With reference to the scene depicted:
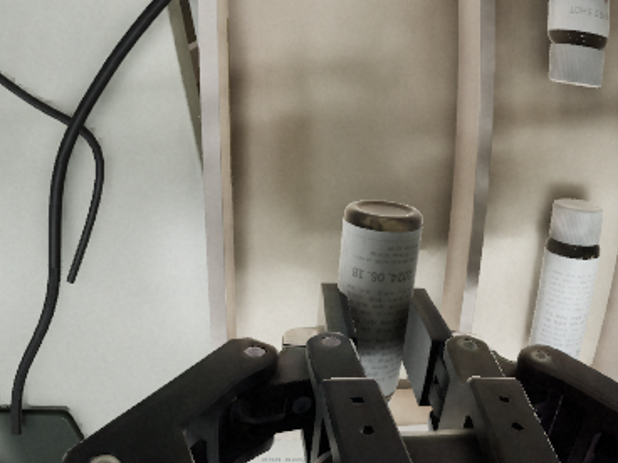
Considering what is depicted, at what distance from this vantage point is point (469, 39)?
0.174 metres

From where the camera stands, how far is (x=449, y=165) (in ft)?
0.653

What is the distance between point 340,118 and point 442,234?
6.1cm

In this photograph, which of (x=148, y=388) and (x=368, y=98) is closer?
(x=368, y=98)

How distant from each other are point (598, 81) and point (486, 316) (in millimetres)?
107

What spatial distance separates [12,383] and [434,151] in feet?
0.762

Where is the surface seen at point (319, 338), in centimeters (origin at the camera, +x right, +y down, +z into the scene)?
(0.3, 2.6, 12.6)

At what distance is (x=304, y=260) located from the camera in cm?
20.7

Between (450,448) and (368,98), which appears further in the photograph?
(368,98)

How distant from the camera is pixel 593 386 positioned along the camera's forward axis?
108 mm

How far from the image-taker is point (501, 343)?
22.3 cm

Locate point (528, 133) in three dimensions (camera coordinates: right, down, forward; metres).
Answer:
(0.088, -0.039, 0.197)

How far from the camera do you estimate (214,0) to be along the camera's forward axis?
0.153 meters

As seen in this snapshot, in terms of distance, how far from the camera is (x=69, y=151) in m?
0.199

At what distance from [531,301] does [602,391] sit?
4.57 inches

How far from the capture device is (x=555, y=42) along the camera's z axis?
0.576 feet

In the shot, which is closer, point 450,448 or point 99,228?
point 450,448
